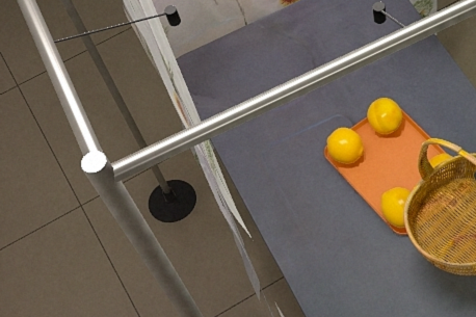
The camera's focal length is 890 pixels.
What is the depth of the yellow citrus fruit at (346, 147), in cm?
194.8
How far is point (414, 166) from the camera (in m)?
2.01
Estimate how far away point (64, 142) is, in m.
3.08
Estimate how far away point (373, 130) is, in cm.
206.5
